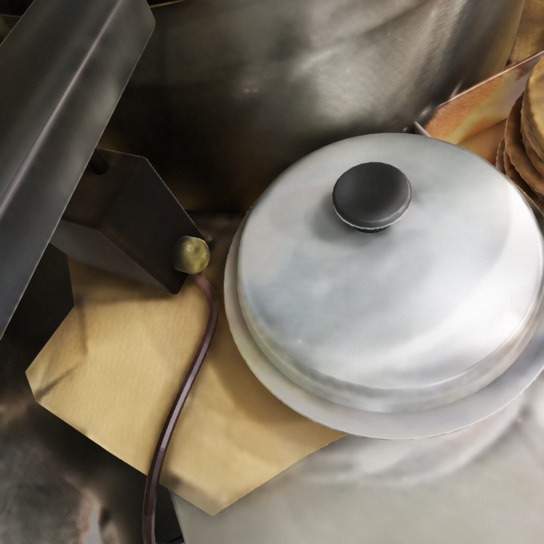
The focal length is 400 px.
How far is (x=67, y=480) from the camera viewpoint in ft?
1.896

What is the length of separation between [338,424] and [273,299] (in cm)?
6.5

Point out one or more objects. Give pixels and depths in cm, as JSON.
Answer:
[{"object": "stacked patty", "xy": [513, 148], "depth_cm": 23.3}, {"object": "pot lid", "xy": [389, 283], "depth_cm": 18.1}]

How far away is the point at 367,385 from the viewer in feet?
0.561

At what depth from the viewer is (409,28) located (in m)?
0.200

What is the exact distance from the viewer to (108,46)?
0.114 meters

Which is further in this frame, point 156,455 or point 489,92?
point 489,92

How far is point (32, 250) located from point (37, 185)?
0.015 m

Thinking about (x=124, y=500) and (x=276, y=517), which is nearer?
(x=276, y=517)

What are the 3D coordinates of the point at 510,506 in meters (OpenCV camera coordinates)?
(0.115, 0.113, 0.194)

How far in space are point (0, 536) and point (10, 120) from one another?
1.722 feet

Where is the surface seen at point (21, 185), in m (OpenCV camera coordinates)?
(-0.055, -0.019, 0.089)

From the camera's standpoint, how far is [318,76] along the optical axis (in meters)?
0.205

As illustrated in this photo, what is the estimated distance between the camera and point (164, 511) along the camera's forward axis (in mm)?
770

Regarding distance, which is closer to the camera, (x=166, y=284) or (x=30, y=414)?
(x=166, y=284)

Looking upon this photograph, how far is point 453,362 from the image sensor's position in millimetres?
166

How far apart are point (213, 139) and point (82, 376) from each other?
0.588 feet

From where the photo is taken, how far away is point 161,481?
0.759 feet
